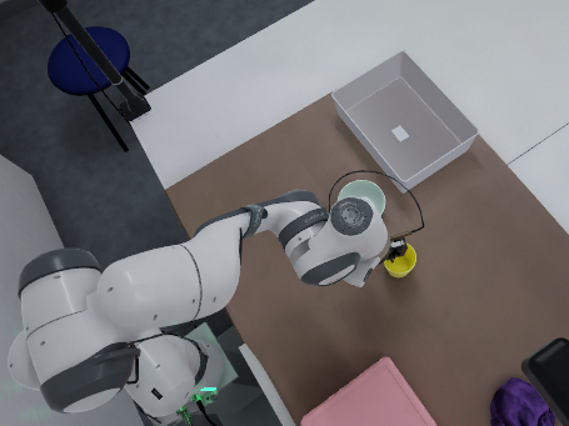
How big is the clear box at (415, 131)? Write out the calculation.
Physical span ≈ 33.0 cm
Edges: (367, 71), (443, 166)
Span in pixels = sqrt((443 - 367)^2 + (166 - 71)^2) = 122 px
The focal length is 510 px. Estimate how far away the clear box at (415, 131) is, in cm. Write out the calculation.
Depth = focal length * physical span / span in pixels = 510 * 33.0 / 122 = 138.0 cm
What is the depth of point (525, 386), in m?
1.07
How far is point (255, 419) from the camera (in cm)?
179.5
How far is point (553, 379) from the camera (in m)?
0.29
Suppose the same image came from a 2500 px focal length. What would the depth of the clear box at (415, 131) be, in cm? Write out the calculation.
Depth = focal length * physical span / span in pixels = 2500 * 33.0 / 122 = 676.2 cm
